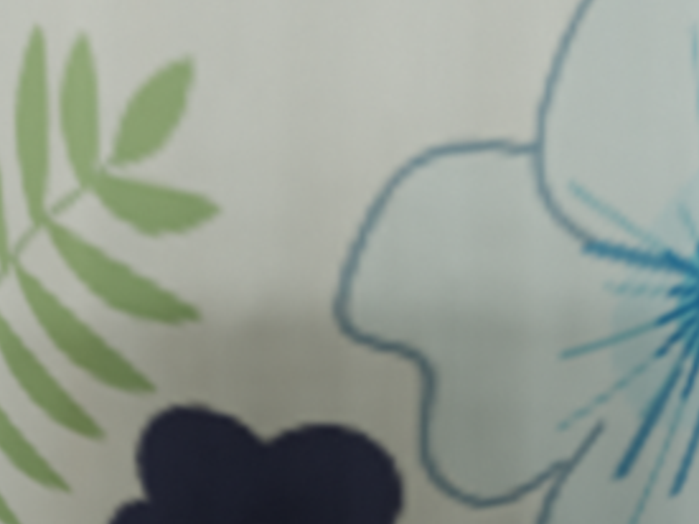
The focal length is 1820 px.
Q1. Along the viewing direction, how far away is the spot at pixel (67, 156)?
A1. 0.095m.

Q2. I'm wondering how far the spot at pixel (420, 400) is from the spot at pixel (67, 156).
A2. 0.023m.

Q3. Quick one: depth of the spot at pixel (255, 120)?
A3. 0.089m.

Q4. At what distance from the camera does the spot at pixel (362, 365) appear?
A4. 0.095m.

Q5. Depth of the spot at pixel (593, 49) from the viewer?
A5. 0.089m.

